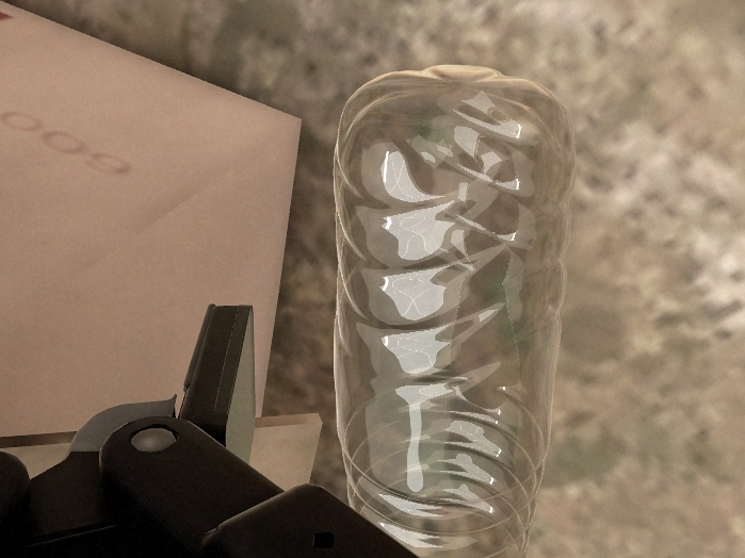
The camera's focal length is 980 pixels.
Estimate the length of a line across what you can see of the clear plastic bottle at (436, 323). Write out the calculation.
Actual size: about 6.2 cm
Endpoints: (334, 323), (561, 323)
Size in pixels = 561 - 334 = 227 px
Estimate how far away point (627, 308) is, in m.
0.292
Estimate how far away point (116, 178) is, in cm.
26.9
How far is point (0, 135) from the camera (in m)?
0.275
